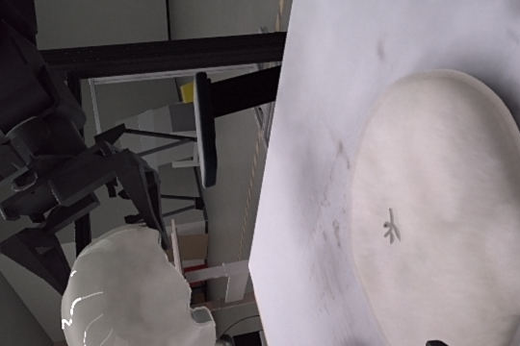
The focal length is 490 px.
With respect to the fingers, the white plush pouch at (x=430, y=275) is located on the right.
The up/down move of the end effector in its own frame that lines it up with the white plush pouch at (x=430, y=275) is 3 centimetres down.
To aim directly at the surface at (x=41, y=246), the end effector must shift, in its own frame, down.
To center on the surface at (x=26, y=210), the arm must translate left.
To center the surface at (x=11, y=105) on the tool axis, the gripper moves 22 centimetres to the left and 3 centimetres down.
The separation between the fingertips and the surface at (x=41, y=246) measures 37 centimetres.
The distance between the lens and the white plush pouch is 20 centimetres.
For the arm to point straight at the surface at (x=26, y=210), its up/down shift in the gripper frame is 11 centimetres down.
